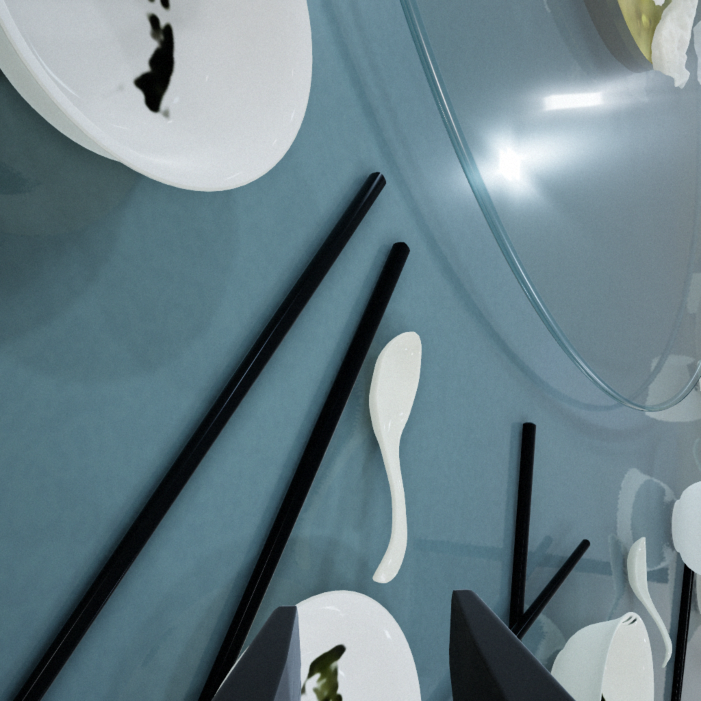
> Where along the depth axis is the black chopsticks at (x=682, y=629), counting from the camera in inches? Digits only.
29.3
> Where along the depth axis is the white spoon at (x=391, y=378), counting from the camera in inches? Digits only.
13.8
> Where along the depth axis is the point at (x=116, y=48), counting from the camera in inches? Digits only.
9.0
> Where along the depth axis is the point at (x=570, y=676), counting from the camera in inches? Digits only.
18.1
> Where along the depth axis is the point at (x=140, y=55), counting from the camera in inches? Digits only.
9.3
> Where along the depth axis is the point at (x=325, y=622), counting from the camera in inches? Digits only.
11.1
